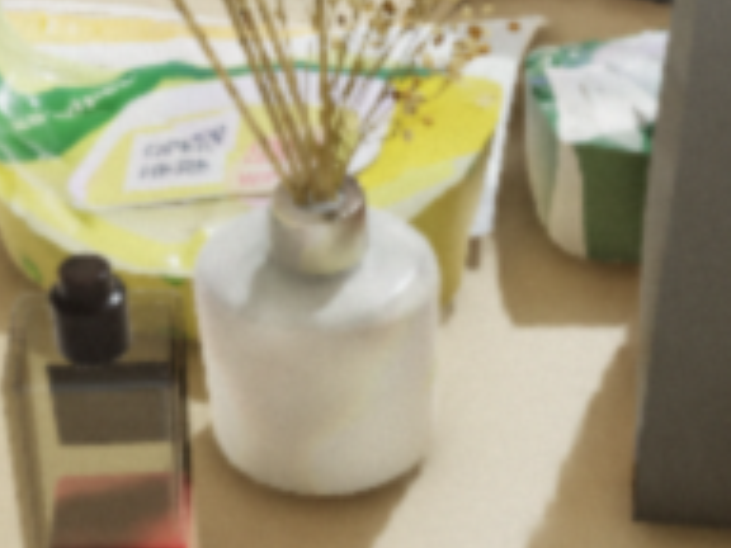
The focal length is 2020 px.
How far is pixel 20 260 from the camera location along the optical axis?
754mm

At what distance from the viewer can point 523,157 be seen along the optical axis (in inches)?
31.89

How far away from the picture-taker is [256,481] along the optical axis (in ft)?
2.23

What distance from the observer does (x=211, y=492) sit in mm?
675

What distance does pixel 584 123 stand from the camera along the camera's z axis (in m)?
0.74

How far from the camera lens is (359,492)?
26.52 inches

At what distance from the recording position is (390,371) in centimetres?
64.0
